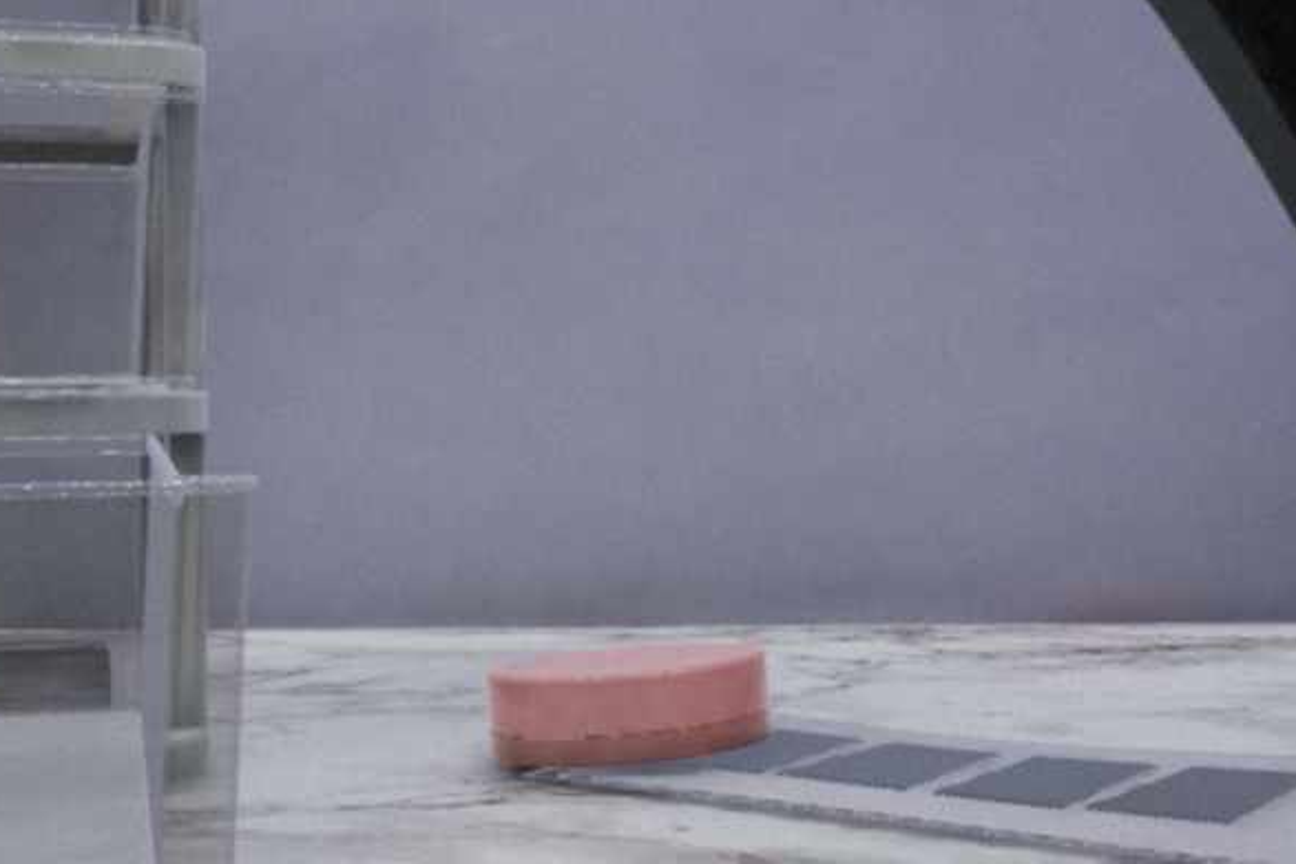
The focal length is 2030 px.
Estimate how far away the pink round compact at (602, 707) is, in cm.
39.7
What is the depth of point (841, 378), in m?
0.606
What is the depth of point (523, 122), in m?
0.603
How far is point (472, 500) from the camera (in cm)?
60.2
